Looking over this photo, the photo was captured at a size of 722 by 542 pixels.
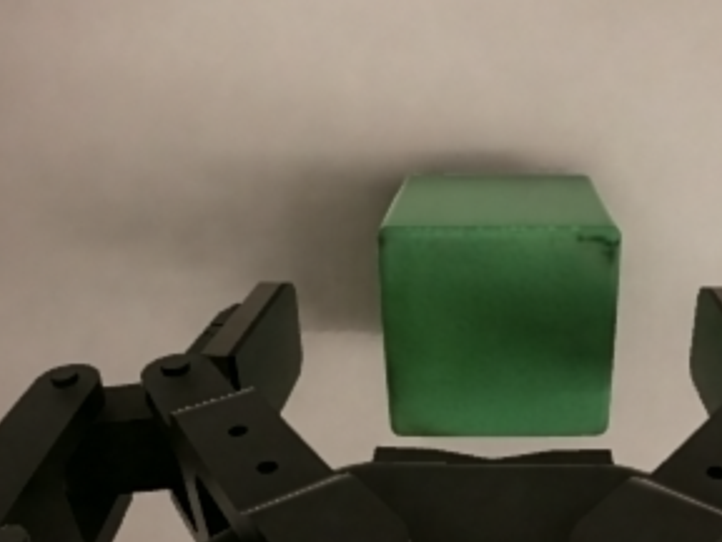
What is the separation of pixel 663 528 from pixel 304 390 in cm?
15.5

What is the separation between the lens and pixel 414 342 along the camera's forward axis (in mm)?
142

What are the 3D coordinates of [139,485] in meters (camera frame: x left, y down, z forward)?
(0.038, 0.035, 0.112)

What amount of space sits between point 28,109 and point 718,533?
20.1 cm

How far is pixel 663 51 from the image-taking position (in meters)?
0.156

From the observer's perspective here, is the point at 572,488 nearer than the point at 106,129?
Yes

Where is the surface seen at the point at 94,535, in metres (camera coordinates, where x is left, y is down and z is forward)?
(0.043, 0.041, 0.103)

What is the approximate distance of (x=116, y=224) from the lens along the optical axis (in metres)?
0.200

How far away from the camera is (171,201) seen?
194mm

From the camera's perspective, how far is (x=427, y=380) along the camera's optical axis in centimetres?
14.5

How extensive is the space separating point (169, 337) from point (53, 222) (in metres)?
0.049

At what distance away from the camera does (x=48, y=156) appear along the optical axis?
196 mm

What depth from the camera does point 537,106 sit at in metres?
0.167

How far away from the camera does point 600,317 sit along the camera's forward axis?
133 mm

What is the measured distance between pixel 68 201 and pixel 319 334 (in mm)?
84
